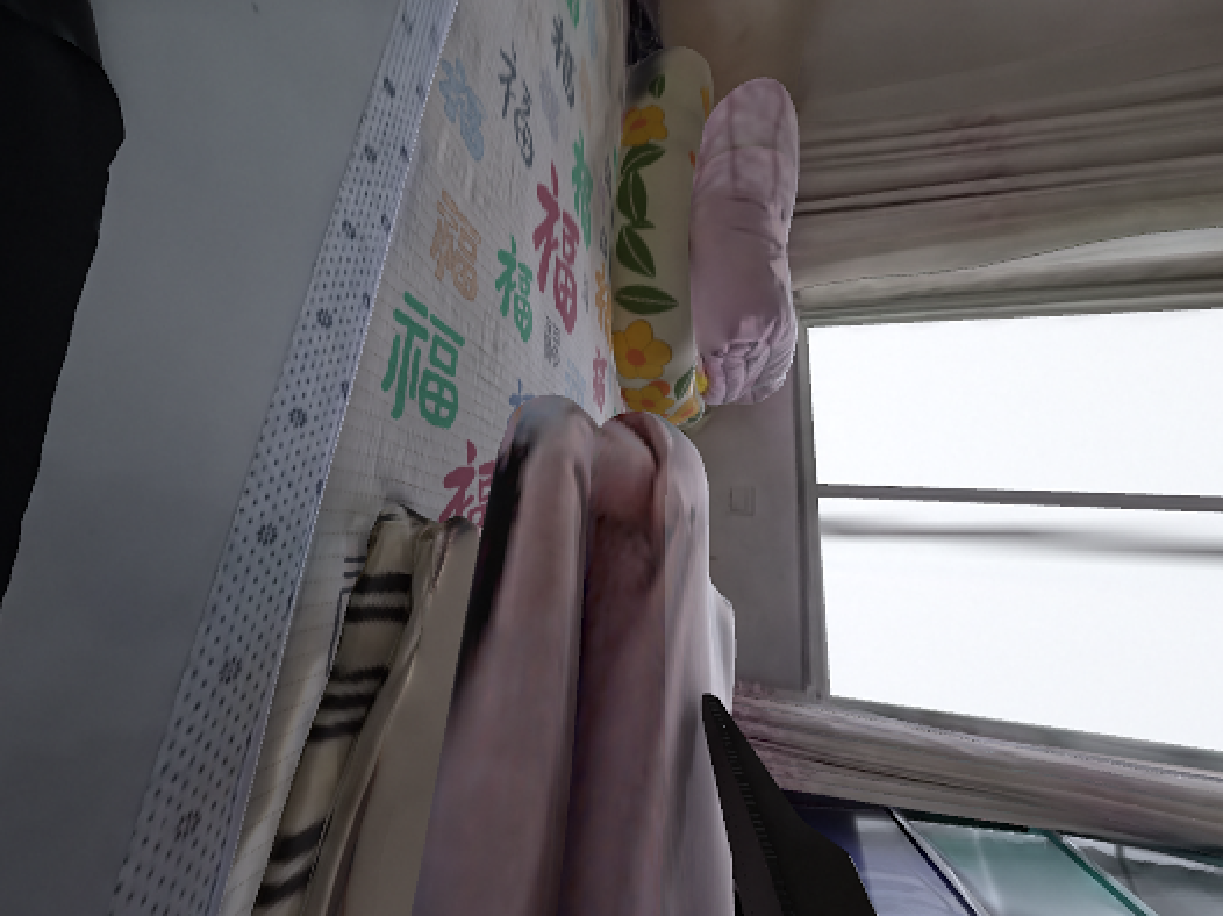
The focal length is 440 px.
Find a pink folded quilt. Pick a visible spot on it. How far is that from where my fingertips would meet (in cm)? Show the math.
Where the fingertips would meet: pixel (623, 699), depth ≈ 10.4 cm
Pink folded quilt: pixel (763, 342), depth ≈ 94.9 cm
Forward = object depth - fingertip depth = 94.9 - 10.4 = 84.5 cm
Right of the fingertips ≈ 38.9 cm
Down from the fingertips ≈ -32.0 cm
Total distance = sqrt(forward^2 + right^2 + down^2) = sqrt(84.5^2 + 38.9^2 + (-32.0)^2) = 98.4 cm
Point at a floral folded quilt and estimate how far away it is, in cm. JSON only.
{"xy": [642, 189], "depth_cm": 98.4}
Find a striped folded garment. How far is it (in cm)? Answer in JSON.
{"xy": [305, 845], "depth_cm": 22.5}
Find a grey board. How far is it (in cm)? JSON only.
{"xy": [270, 101], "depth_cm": 20.0}
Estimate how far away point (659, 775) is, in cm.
7.8
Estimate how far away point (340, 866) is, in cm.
23.7
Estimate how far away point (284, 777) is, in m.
0.219
